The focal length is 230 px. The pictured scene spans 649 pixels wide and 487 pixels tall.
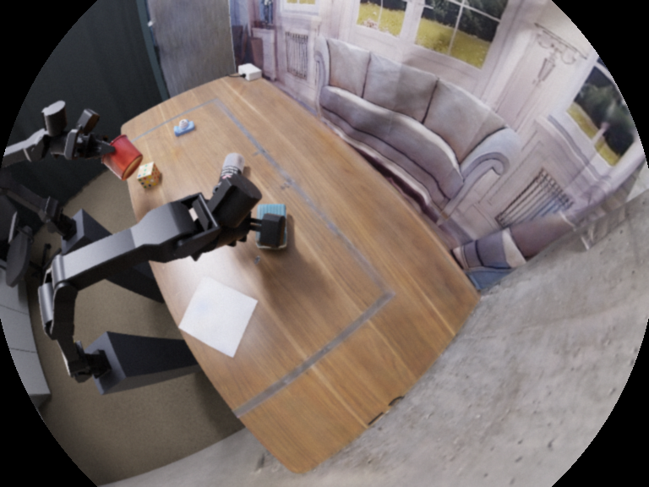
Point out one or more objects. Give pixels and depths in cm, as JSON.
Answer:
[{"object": "cube", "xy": [151, 180], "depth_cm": 56.0}, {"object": "white power outlet box", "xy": [252, 71], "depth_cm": 85.4}, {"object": "red cup", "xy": [123, 150], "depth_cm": 35.1}, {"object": "white paper towel", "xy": [203, 317], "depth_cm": 46.9}]

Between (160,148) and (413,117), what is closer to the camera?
(413,117)

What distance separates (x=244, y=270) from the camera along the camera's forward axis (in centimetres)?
53.3

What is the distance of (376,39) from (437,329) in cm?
76.8

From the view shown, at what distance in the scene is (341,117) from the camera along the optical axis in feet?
2.30

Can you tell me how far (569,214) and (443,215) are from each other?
36.7 cm

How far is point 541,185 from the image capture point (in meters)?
0.31

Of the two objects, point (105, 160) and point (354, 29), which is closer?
point (105, 160)

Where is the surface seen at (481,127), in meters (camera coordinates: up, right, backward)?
(0.257, 0.346, -0.378)

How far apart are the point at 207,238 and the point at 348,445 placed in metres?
0.54

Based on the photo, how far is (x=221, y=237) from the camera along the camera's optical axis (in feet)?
1.08

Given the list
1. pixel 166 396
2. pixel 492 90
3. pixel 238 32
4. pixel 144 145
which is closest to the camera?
pixel 492 90

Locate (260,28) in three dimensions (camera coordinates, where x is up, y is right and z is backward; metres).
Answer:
(0.954, -0.283, -0.671)

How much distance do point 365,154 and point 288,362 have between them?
0.68 meters

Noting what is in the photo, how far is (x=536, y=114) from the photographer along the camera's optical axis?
0.827 ft

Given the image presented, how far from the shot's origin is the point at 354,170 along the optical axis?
0.72 m

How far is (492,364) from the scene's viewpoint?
0.32m

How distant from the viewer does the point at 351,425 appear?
0.42m
